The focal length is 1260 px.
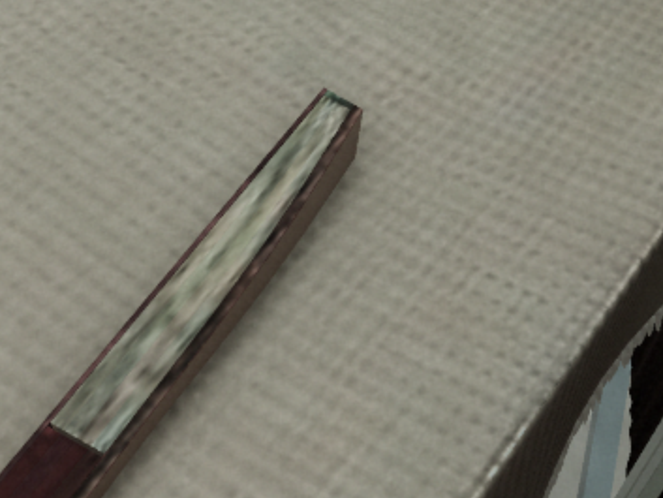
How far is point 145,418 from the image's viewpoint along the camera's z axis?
450 millimetres

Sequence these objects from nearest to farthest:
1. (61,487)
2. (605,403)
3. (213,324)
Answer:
(61,487) < (213,324) < (605,403)

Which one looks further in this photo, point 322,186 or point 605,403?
point 605,403

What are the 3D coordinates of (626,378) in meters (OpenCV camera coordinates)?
(0.283, 0.125, 1.211)

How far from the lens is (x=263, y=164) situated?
0.52 m

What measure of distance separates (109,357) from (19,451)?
48mm

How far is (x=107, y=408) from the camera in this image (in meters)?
0.45

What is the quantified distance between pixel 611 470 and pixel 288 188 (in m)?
0.72

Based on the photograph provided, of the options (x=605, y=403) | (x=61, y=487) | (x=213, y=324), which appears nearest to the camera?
(x=61, y=487)

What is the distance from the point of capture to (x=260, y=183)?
0.52 meters

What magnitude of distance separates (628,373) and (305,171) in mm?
772

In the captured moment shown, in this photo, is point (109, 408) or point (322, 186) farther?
point (322, 186)

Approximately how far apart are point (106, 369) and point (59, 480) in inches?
1.82

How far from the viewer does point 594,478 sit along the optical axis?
3.724ft

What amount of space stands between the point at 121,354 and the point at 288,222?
0.288 feet

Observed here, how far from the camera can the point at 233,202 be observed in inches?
20.03

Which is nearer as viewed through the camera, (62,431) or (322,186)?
(62,431)

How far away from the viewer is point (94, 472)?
437 millimetres

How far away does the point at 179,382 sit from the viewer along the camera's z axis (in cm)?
46.5

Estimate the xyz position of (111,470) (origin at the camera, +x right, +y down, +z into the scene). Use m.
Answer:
(-0.078, 0.078, 0.442)

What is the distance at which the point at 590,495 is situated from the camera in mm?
1123

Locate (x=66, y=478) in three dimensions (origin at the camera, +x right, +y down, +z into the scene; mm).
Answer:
(-92, 80, 435)

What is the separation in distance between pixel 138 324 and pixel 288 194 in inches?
3.32
